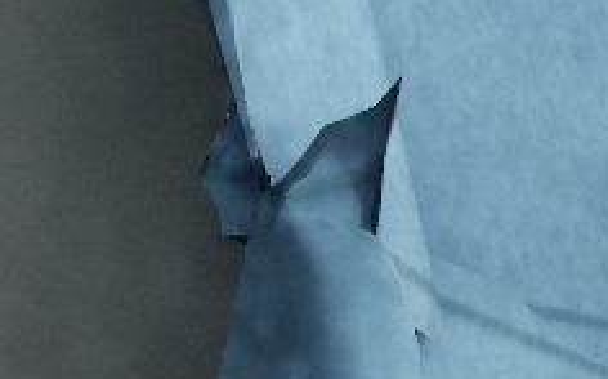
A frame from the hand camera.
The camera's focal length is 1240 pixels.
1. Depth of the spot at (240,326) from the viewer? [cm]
9.9
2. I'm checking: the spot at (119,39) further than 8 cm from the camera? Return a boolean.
True
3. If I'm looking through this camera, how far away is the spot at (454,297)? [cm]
16.6
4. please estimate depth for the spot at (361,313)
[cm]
9.1
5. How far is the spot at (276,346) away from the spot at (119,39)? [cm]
9.1
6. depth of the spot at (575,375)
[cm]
18.6
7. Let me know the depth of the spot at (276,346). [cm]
9.2
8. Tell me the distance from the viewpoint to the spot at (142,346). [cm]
16.7
